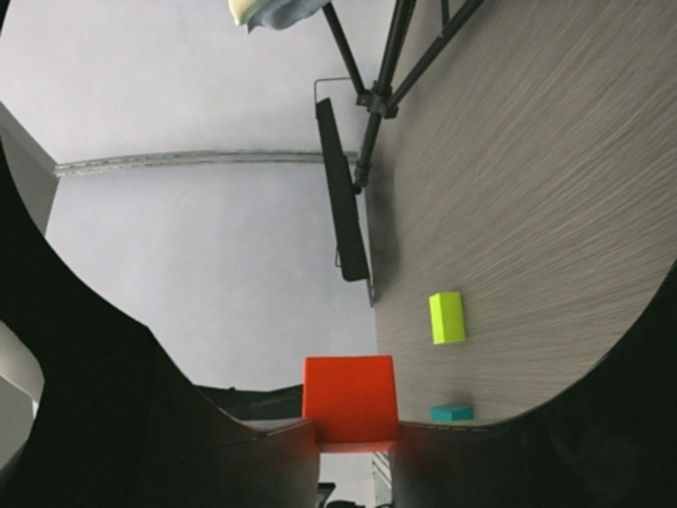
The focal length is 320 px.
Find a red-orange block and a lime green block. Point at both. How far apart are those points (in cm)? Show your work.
Red-orange block: at (349, 392), depth ≈ 8.1 cm
Lime green block: at (450, 321), depth ≈ 30.7 cm
Difference across the image ≈ 11.3 cm
Depth difference = 30.7 − 8.1 = 22.6 cm
Distance = √(difference across the image² + depth difference²) = √(11.3² + 22.6²) = 25.3 cm
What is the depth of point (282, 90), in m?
0.616
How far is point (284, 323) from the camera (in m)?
0.718
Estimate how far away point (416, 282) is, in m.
0.441
